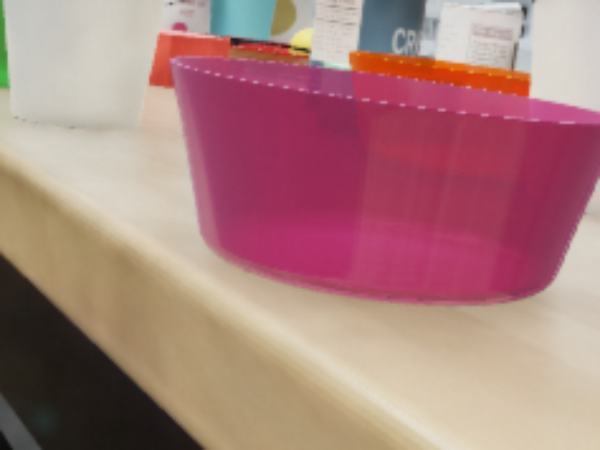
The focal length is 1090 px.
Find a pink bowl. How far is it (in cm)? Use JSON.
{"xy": [418, 195], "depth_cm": 24.2}
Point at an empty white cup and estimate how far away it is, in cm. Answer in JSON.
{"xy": [62, 39], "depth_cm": 47.4}
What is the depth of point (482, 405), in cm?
19.9
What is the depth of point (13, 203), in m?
0.39
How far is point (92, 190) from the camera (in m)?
0.35
